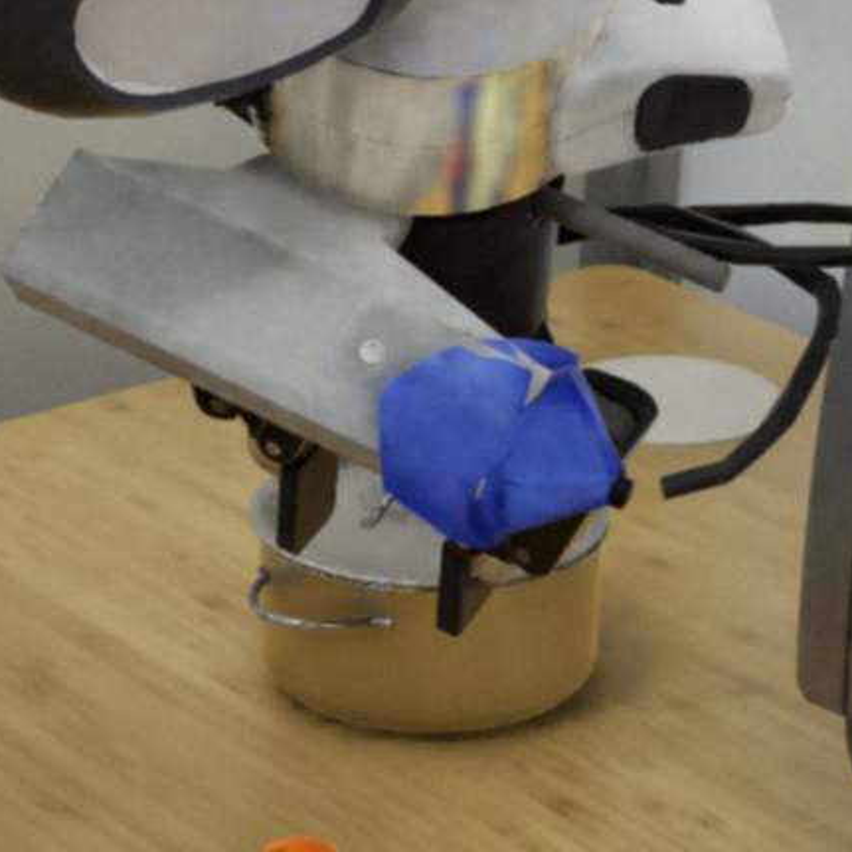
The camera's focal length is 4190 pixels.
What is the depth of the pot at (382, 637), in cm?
140.1
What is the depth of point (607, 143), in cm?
100.9
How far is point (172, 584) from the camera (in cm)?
148.7
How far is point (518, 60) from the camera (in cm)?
97.1
